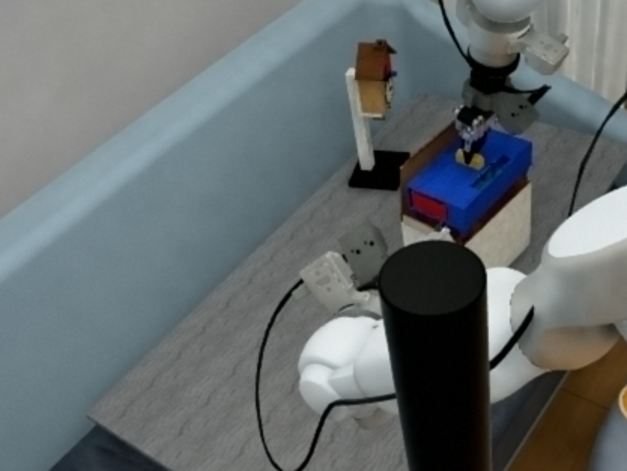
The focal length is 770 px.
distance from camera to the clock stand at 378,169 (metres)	1.5
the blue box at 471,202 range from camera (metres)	1.1
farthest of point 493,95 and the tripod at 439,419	point 493,95
